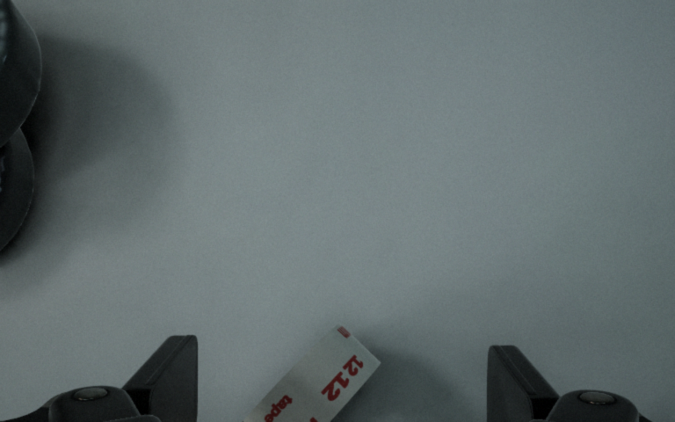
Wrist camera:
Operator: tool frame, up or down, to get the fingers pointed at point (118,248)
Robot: Up
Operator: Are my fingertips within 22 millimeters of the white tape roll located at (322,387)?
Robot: Yes
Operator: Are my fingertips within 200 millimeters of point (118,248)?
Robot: Yes
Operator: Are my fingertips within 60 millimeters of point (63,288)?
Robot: No
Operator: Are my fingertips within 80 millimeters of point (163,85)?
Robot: No
